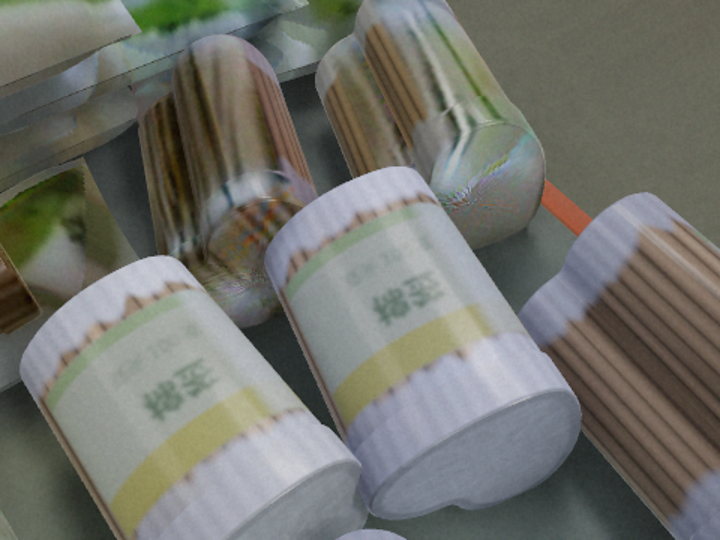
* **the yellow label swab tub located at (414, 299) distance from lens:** 19 centimetres
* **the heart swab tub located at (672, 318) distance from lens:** 19 centimetres
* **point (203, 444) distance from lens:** 17 centimetres
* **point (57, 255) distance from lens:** 25 centimetres
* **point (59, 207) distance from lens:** 26 centimetres
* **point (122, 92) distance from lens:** 29 centimetres
